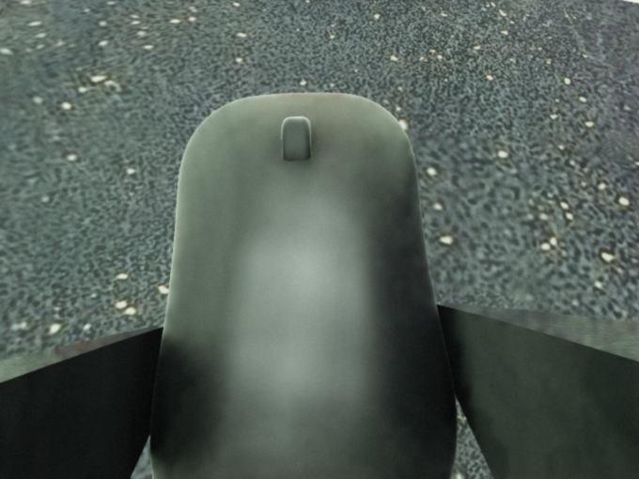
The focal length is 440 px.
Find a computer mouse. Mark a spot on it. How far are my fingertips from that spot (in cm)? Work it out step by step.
Where the fingertips would meet: at (308, 330), depth ≈ 11.3 cm
Computer mouse: at (298, 313), depth ≈ 8.3 cm
Forward = object depth - fingertip depth = 8.3 - 11.3 = -3.0 cm
Right of the fingertips ≈ 0.2 cm
Down from the fingertips ≈ -1.1 cm
Distance = sqrt(forward^2 + right^2 + down^2) = sqrt((-3.0)^2 + 0.2^2 + (-1.1)^2) = 3.2 cm
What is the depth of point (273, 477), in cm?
7.7
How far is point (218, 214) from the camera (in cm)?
9.6
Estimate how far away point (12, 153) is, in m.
0.281
